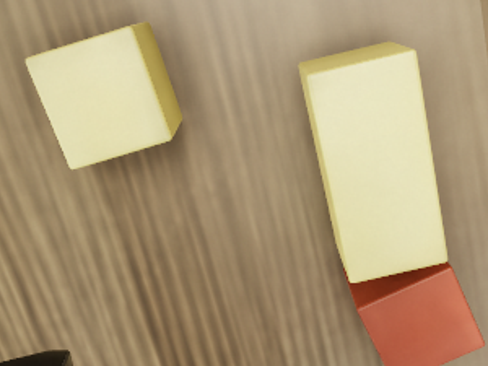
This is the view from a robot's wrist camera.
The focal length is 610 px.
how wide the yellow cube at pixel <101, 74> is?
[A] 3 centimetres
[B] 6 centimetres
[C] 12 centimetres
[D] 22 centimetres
A
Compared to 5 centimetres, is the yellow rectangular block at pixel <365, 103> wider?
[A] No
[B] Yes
A
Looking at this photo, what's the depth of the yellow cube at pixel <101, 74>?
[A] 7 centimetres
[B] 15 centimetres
B
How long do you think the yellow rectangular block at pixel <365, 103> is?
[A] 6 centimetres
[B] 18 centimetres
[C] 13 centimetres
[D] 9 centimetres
A
